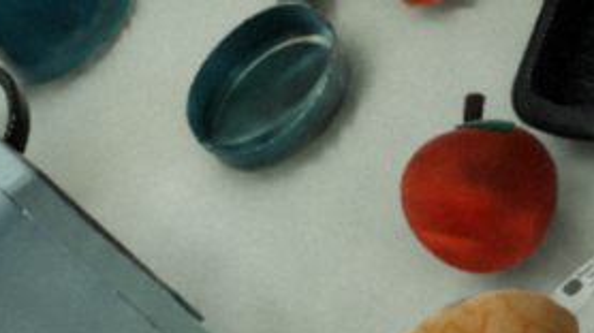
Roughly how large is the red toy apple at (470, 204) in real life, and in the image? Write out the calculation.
True size ≈ 7.9 cm
Opposite edges: (428, 251), (534, 136)
Size in the image = √((534 - 428)² + (251 - 136)²) = 156 px
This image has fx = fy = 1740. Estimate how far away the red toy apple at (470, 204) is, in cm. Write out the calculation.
Distance from the camera = focal length · true size / size in the image = 1740 · 7.9 / 156 = 88.1 cm
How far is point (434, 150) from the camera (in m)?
0.888
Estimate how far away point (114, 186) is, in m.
1.168
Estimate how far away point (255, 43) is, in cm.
113.5
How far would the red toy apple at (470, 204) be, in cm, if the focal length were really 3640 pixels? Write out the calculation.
Distance from the camera = focal length · true size / size in the image = 3640 · 7.9 / 156 = 184.3 cm
